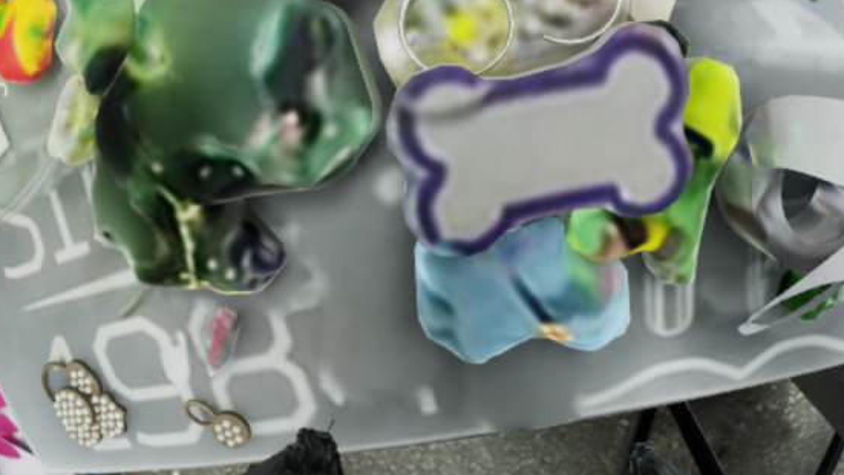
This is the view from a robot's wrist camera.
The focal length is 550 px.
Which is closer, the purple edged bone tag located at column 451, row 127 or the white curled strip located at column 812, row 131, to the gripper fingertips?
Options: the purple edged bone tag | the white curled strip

the purple edged bone tag

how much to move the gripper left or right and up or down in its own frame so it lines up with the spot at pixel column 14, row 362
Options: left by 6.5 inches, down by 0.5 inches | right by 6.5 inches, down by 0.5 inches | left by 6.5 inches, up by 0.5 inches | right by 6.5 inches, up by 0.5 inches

left by 6.5 inches, down by 0.5 inches

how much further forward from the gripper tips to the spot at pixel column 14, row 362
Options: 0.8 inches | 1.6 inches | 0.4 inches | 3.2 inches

1.6 inches

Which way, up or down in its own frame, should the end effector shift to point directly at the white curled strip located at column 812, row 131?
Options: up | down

up

